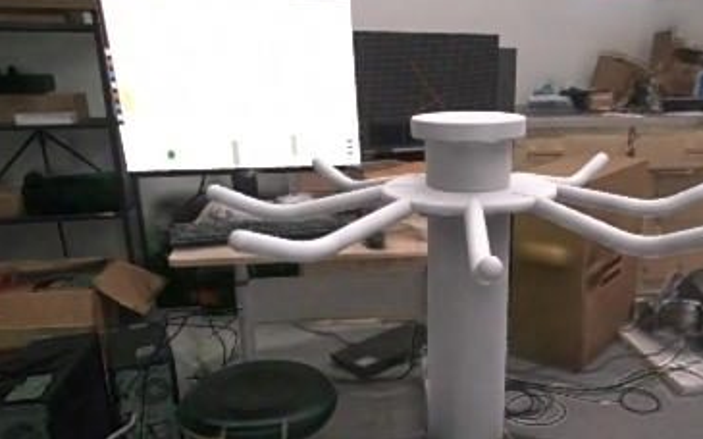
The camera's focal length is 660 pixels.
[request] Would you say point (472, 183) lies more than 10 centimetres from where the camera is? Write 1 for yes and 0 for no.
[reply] 1
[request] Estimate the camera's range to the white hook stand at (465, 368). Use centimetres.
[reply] approx. 14.6 centimetres
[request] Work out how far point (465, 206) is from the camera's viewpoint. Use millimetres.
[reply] approx. 127 millimetres
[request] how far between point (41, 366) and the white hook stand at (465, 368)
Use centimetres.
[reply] approx. 175.0 centimetres
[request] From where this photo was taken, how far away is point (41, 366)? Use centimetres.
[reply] approx. 168.4 centimetres
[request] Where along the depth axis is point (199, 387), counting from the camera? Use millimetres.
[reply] approx. 1379 millimetres
